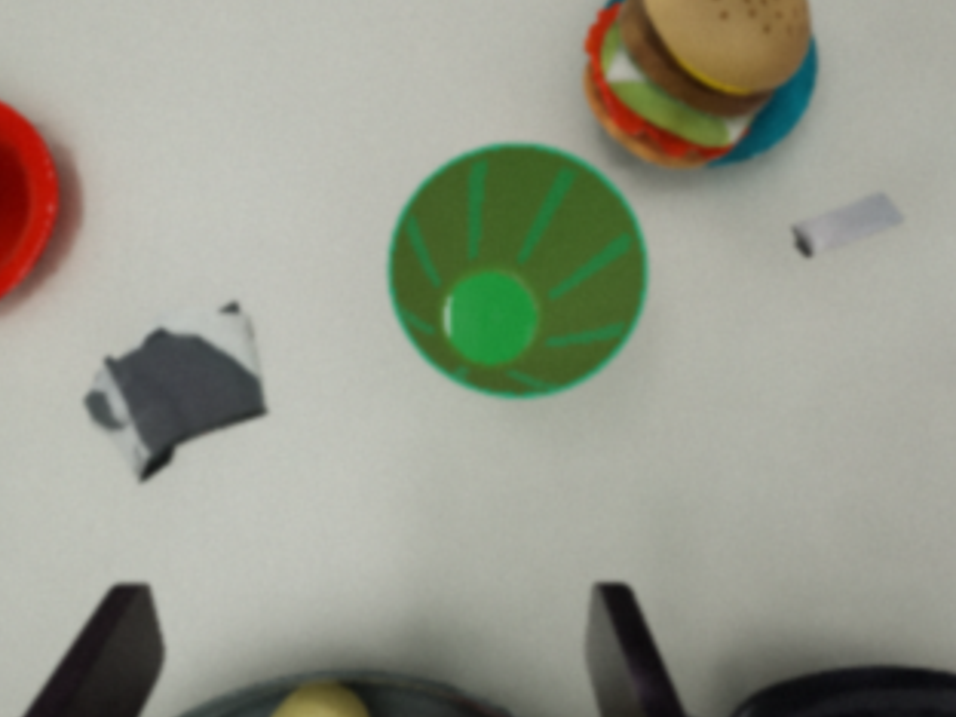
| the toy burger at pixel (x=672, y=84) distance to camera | 21 cm. |
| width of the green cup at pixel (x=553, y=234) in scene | 8 cm. |
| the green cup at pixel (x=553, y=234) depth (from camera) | 22 cm. |
